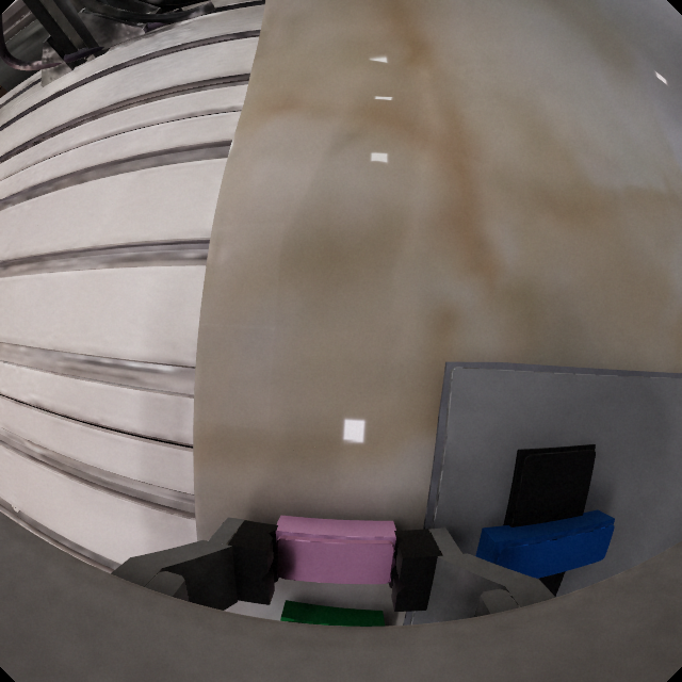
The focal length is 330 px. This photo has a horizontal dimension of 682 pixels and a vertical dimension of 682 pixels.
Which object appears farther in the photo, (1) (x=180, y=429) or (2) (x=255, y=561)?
(1) (x=180, y=429)

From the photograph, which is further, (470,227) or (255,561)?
(470,227)

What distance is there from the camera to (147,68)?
0.334 feet

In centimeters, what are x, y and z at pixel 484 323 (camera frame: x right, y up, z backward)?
(4.1, 0.5, -8.8)

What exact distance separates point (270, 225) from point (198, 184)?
0.107ft

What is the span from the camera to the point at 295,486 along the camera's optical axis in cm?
8.5

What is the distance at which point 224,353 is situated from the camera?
0.09m

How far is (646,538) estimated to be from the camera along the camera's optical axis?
75mm

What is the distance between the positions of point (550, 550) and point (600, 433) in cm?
4.2

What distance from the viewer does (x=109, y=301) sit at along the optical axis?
91 millimetres

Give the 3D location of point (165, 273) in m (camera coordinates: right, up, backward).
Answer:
(-0.056, 0.021, -0.091)

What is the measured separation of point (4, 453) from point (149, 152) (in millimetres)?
151

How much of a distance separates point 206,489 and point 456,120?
0.15m

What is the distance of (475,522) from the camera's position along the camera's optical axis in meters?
0.08

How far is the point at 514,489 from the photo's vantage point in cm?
7.9

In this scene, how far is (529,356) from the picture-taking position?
0.09m
